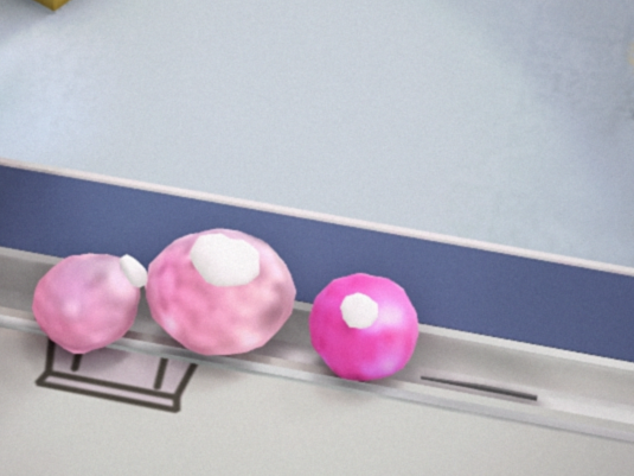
**How much is the distance from the pink ball at [78, 313] to the magenta ball at [369, 337]? (Unit: centimeters) No need to be exact. Answer in JSON.**
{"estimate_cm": 7}

**Check whether the width of the magenta ball at [369, 337] is under 4 cm. Answer in JSON.**
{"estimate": true}

**Would the pink ball at [78, 313] go between two walls 5 cm apart? Answer in JSON.**
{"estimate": true}

